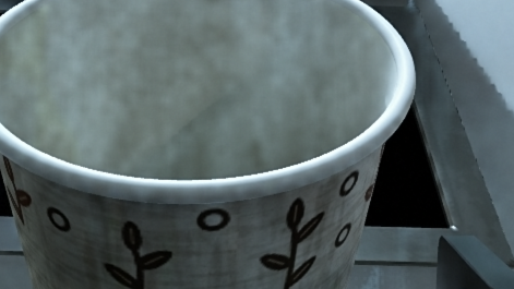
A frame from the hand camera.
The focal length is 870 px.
Input: Starting from the current fingertip position, how should the arm move in the gripper frame to reach pixel [242, 89]? I need it in centimeters. Digits only. Use signs: + is right and up and forward.
Output: [+0.6, +3.3, +4.3]
Input: I'd like to know the vertical offset, gripper frame, from my fingers' line to the cup at [156, 117]. I need it in centimeters. Digits only. Use signs: + is up.
Output: +2.6
Input: left or right of the jaws: the cup at [156, 117]
Output: left
Input: How far should the end effector advance along its axis to be level with the cup at [156, 117]? I need it in centimeters. Digits only.
Output: 4.6
